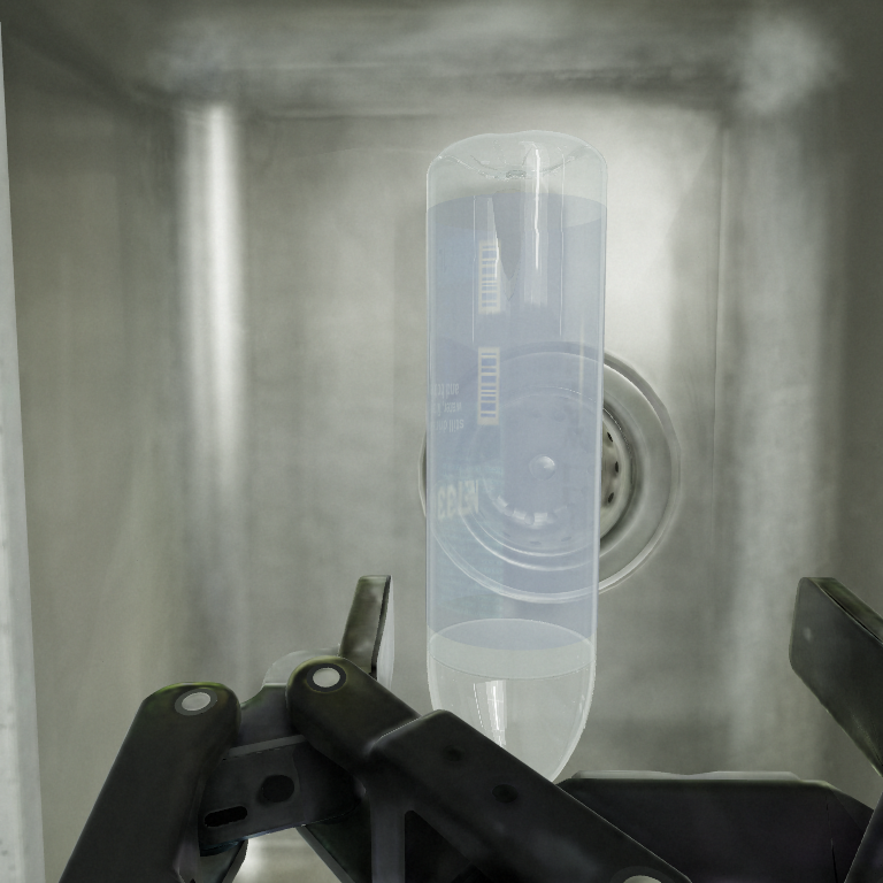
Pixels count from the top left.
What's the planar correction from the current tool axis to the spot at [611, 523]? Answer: 4.6 centimetres right; 5.1 centimetres down
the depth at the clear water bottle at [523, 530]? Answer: 27.2 centimetres
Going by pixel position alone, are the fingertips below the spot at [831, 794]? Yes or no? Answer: no
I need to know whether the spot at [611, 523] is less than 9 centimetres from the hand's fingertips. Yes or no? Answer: no
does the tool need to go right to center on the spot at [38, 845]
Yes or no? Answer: no
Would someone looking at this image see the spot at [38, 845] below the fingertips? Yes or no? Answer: yes
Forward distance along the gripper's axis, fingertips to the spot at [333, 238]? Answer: 18.8 centimetres
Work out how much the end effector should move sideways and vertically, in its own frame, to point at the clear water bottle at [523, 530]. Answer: 0.3 centimetres left; 2.6 centimetres down
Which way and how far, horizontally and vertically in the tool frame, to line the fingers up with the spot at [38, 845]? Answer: 14.7 centimetres left; 9.0 centimetres down
